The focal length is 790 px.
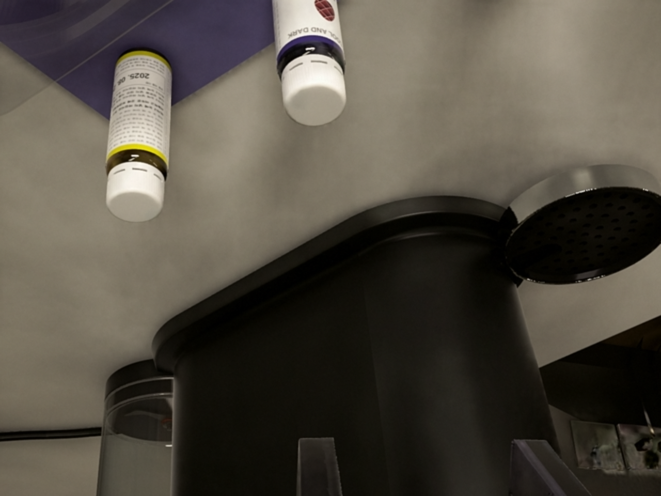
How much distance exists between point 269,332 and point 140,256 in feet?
0.292

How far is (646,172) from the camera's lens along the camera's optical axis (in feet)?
1.320

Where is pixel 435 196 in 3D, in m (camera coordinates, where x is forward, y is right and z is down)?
(0.437, 0.058, -0.028)

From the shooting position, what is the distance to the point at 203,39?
33.5 cm

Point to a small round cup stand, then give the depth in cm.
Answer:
(552,231), 42.1 cm

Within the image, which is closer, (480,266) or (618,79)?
(618,79)

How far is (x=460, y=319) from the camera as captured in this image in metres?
0.411

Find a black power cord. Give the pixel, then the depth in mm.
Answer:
(4, 437), 644 mm

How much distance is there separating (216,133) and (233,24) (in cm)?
6.9

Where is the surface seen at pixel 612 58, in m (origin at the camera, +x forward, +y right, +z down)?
(0.367, 0.131, -0.088)

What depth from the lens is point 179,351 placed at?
0.530 metres

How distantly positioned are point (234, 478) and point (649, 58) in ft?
1.011

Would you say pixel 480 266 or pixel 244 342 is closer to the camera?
pixel 480 266

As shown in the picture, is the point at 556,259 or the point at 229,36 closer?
the point at 229,36

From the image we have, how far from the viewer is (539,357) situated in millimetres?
623

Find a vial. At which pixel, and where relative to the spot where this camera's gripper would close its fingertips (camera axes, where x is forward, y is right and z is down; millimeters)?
(138, 114), offset (139, -95, -102)

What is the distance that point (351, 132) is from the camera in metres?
0.393

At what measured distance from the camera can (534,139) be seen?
0.409 metres

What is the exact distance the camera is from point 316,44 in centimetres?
26.3

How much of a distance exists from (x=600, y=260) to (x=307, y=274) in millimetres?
169
